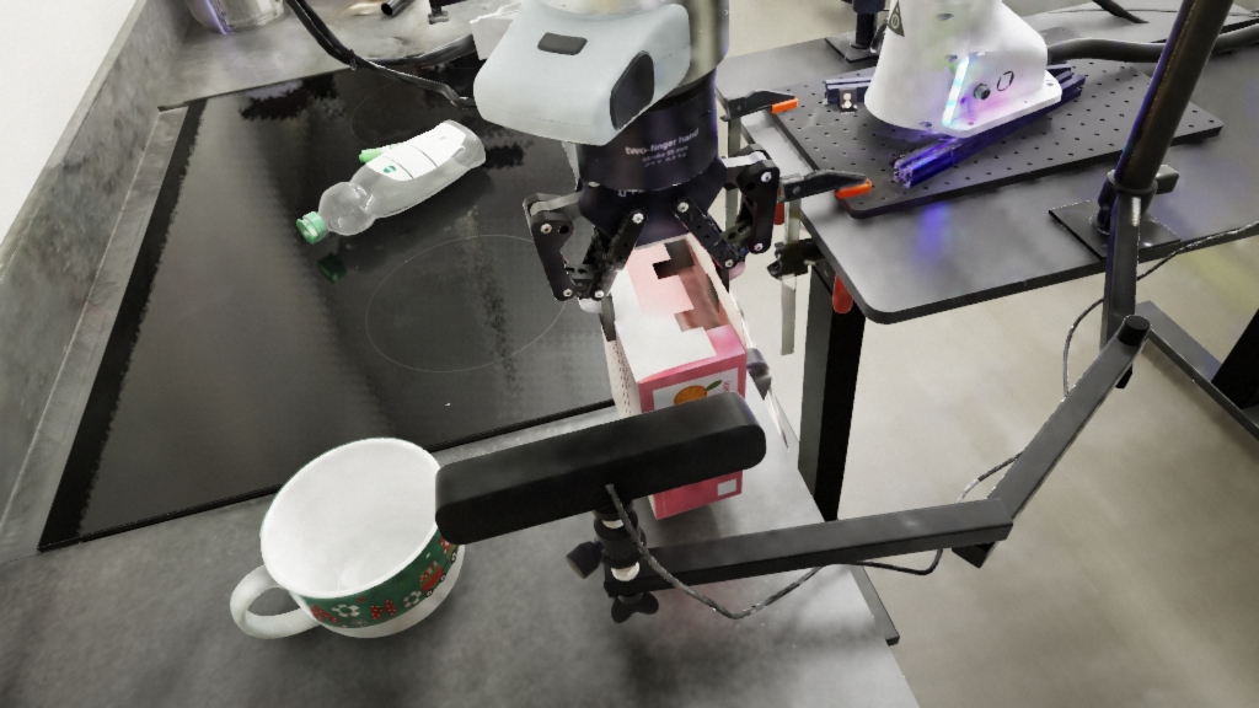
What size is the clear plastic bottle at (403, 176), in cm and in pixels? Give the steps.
Actual span ≈ 20.4 cm
Endpoints: (323, 220), (477, 136)
Span in the image = sqrt((477 - 323)^2 + (220 - 136)^2) = 175 px
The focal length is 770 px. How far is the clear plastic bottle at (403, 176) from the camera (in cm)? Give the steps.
Depth = focal length * actual span / span in the image = 770 * 20.4 / 175 = 89.8 cm
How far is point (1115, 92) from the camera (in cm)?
96.3
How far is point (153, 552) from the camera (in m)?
0.604
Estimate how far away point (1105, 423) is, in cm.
170.2
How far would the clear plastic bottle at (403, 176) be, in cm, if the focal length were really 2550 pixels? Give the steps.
Depth = focal length * actual span / span in the image = 2550 * 20.4 / 175 = 297.3 cm
